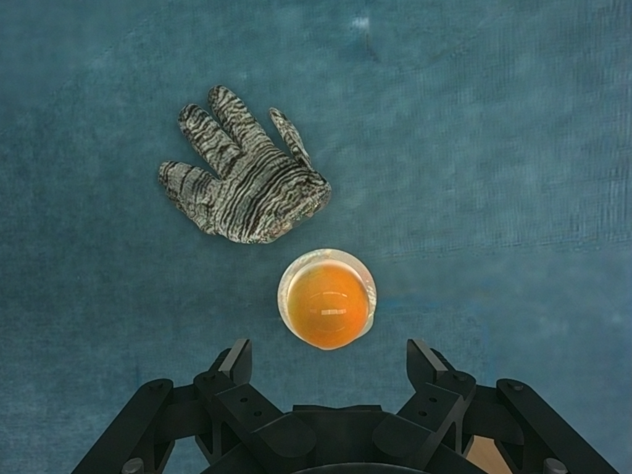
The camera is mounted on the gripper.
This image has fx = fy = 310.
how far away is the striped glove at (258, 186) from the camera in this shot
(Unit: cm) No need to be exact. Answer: 25 cm, roughly.
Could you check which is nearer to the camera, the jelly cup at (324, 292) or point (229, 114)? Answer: It looks like the jelly cup at (324, 292) is nearer.
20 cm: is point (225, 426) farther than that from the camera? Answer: no
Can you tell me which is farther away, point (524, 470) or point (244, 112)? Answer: I think point (244, 112).
